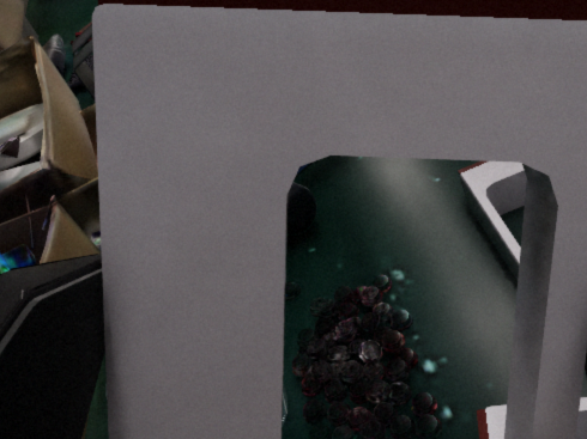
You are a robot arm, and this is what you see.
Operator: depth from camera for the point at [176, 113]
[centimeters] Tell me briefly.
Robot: The distance between the lens and the point at [176, 113] is 9.0 cm.
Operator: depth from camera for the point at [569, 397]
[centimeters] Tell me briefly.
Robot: The distance between the lens and the point at [569, 397] is 9.7 cm.
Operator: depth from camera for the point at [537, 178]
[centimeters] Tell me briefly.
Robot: The distance between the lens and the point at [537, 178] is 9.9 cm.
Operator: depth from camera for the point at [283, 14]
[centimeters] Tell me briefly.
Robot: The distance between the lens and the point at [283, 14] is 8.6 cm.
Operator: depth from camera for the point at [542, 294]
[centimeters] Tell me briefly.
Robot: The distance between the lens and the point at [542, 294] is 9.6 cm.
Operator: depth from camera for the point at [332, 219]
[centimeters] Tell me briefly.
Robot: The distance between the lens and the point at [332, 219] is 38.8 cm.
